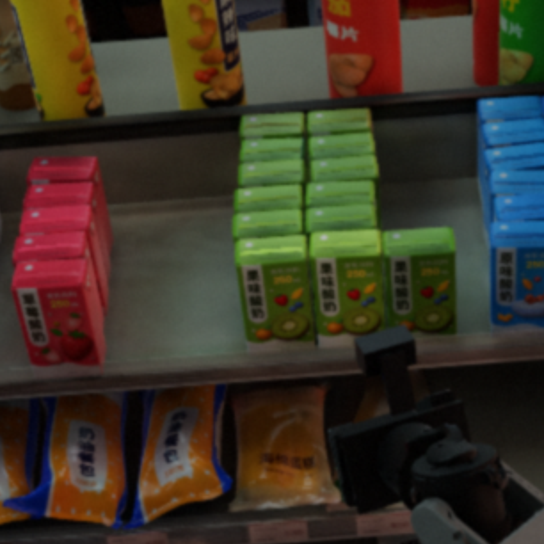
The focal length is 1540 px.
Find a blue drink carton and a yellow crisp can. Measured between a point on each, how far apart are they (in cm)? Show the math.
Blue drink carton: pixel (523, 287), depth ≈ 139.2 cm
Yellow crisp can: pixel (216, 59), depth ≈ 155.9 cm
Difference across the image ≈ 38.1 cm
Depth difference = 155.9 − 139.2 = 16.7 cm
Distance = √(difference across the image² + depth difference²) = √(38.1² + 16.7²) = 41.6 cm
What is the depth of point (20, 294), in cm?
135.5
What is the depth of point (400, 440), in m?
1.18
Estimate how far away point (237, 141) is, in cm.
158.6
